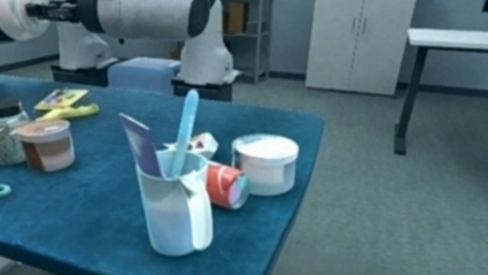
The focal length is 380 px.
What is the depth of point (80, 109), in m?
0.900
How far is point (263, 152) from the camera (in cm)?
56.8
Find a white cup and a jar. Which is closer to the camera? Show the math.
White cup: pixel (179, 199), depth ≈ 40.3 cm
Jar: pixel (6, 146), depth ≈ 64.4 cm
Depths: 40.3 < 64.4
Closer: white cup
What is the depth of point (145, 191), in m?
0.409
